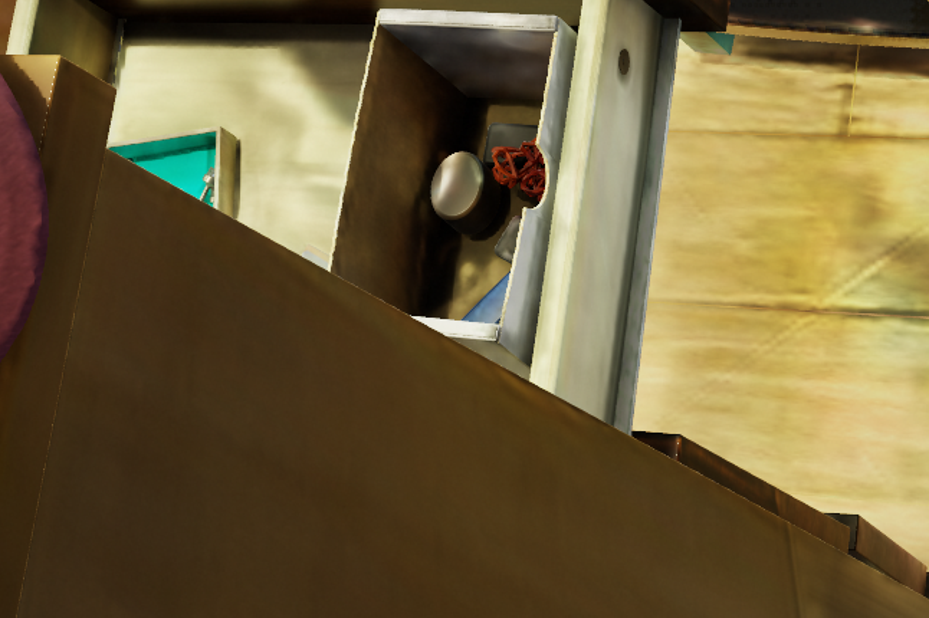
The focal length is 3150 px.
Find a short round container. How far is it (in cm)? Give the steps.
Pixel: (456, 190)
Endpoints: (438, 166), (491, 219)
Size in the image = sqrt((491 - 438)**2 + (219 - 166)**2) = 75 px
Actual size ~ 3.3 cm
Depth = focal length * actual size / size in the image = 3150 * 3.3 / 75 = 138.6 cm
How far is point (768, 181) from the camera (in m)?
2.430
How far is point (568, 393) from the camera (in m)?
1.297
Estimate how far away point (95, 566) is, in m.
0.931
